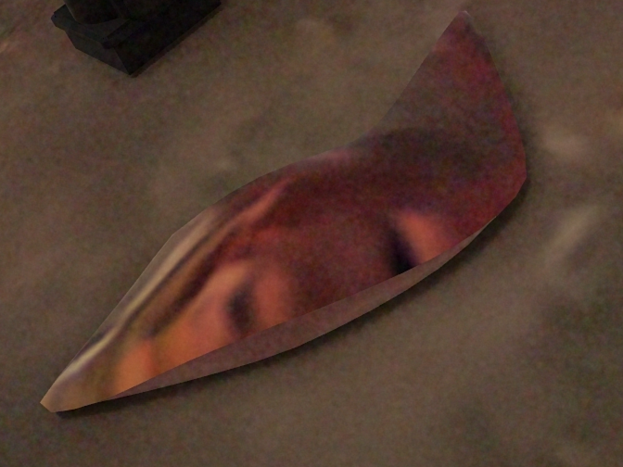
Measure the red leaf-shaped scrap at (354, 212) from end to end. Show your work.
Real size ≈ 15.0 cm
Edges: (116, 398), (507, 95)
Size in pixels = √((507 - 116)² + (398 - 95)²) = 495 px
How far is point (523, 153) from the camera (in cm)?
25.7
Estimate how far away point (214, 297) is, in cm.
23.1
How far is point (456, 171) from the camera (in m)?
0.24
